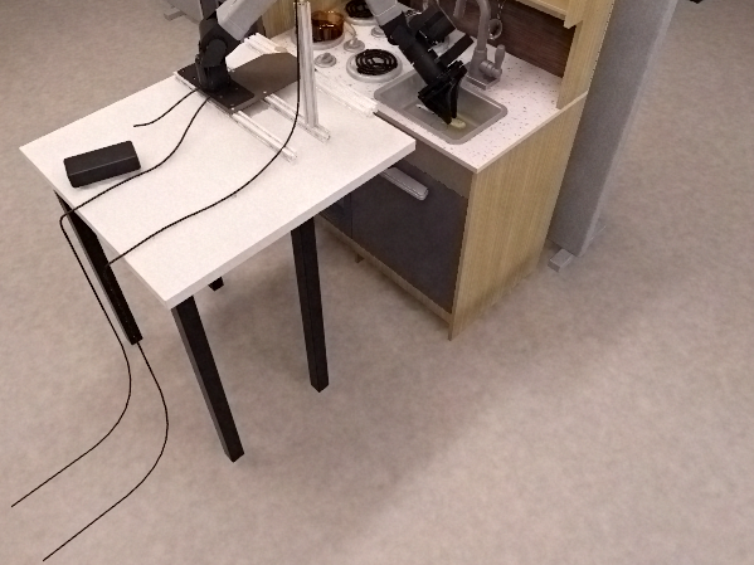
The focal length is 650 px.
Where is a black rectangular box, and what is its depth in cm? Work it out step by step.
Pixel: (115, 157)
Endpoints: (66, 174), (136, 153)
Apparent size = sqrt((136 - 66)**2 + (174 - 153)**2) = 73 px
Physical size ~ 12.9 cm
Depth = focal length * physical size / apparent size = 650 * 12.9 / 73 = 114.9 cm
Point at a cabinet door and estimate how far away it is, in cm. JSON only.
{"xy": [402, 198], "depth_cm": 155.5}
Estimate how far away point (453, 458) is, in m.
1.530
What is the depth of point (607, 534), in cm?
140.7
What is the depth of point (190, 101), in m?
1.388
